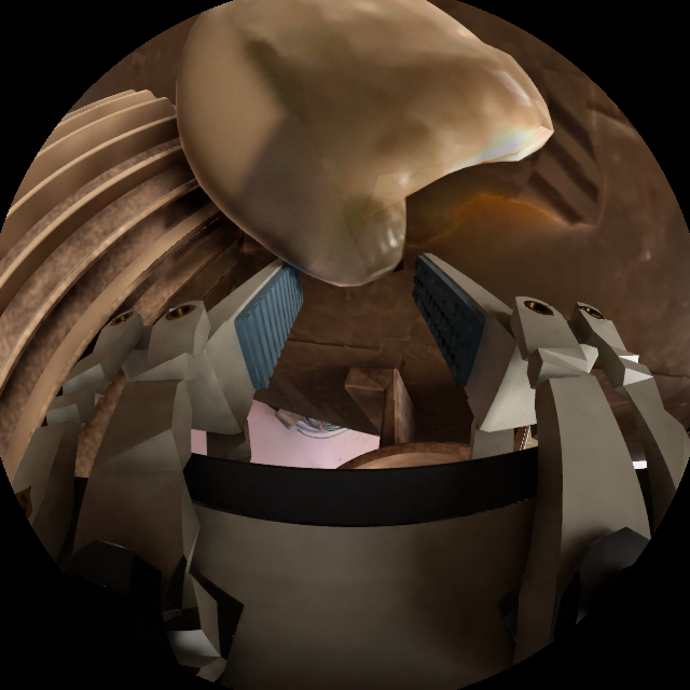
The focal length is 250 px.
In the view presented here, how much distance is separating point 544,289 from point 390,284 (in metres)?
0.075

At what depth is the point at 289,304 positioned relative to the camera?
3.13 inches

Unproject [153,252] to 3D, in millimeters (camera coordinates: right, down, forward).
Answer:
(-68, -33, 67)

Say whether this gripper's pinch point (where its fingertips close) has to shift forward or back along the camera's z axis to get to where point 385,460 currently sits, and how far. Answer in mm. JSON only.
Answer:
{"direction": "forward", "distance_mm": 17}

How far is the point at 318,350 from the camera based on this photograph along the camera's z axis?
0.638 ft

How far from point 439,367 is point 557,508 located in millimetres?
153

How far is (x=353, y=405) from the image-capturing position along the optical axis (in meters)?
0.257

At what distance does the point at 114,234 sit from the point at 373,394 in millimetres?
165

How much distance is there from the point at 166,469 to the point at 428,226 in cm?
10.5

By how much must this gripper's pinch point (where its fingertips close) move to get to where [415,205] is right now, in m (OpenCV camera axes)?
(0.022, -0.026, -0.014)

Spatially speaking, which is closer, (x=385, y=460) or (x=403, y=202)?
(x=403, y=202)

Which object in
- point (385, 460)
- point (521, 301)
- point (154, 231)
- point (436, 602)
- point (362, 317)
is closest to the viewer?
point (436, 602)

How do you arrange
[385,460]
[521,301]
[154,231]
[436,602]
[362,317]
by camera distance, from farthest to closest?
[362,317]
[385,460]
[154,231]
[521,301]
[436,602]

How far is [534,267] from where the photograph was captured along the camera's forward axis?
0.262 feet

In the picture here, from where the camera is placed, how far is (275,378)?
28.1 centimetres

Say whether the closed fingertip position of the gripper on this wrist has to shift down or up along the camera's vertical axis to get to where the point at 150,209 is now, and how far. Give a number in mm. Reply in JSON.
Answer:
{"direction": "up", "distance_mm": 17}

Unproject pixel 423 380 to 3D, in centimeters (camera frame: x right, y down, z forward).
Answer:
(5.6, 2.5, 17.3)

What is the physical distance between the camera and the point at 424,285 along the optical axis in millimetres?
83

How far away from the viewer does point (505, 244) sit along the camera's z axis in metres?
0.079

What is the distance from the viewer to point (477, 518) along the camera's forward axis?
0.046 ft

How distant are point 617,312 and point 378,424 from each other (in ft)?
0.645

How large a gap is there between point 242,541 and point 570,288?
130 millimetres

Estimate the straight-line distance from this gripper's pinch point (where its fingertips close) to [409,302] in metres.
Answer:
0.039

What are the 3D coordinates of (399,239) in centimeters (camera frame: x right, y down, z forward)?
(1.9, -3.6, 7.9)

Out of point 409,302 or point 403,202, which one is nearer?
point 403,202

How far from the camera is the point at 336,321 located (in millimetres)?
158

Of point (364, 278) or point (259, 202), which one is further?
point (364, 278)
